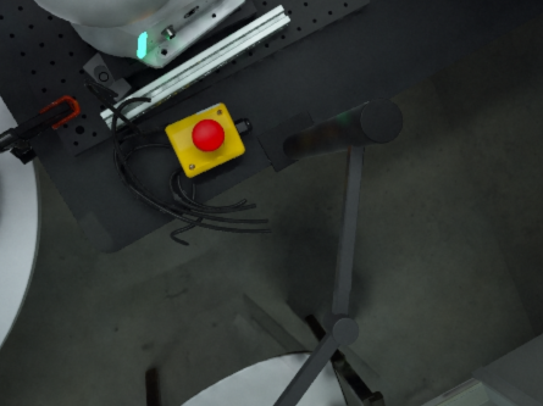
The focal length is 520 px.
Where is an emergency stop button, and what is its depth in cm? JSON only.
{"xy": [204, 131], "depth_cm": 60.4}
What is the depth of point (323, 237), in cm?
169.6
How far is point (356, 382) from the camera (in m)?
1.215
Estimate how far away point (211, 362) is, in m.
1.627
